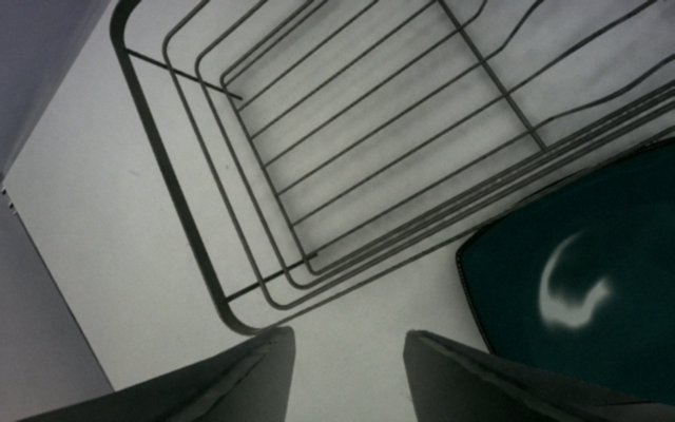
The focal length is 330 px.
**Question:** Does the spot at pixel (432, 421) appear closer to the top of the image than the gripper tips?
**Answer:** No

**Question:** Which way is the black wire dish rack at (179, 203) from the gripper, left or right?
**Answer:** Left

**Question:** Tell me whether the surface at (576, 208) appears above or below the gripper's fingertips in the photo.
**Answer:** Above

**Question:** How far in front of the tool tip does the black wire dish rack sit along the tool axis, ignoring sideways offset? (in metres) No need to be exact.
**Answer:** 0.12 meters

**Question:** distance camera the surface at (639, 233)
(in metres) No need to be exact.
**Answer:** 0.21 meters

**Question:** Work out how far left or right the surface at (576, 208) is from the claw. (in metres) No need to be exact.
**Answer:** Right: 0.15 meters

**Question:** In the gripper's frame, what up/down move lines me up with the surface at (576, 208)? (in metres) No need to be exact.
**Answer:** Down: 0.03 meters

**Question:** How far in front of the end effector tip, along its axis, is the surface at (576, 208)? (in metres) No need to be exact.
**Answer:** 0.12 meters

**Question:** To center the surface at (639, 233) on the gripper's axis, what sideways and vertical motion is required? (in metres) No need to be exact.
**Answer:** Right: 0.19 meters, down: 0.04 meters

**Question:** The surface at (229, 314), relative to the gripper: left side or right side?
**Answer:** Left

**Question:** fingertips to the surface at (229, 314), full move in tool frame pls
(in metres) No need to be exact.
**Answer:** Left: 0.07 meters, down: 0.08 meters, forward: 0.07 meters

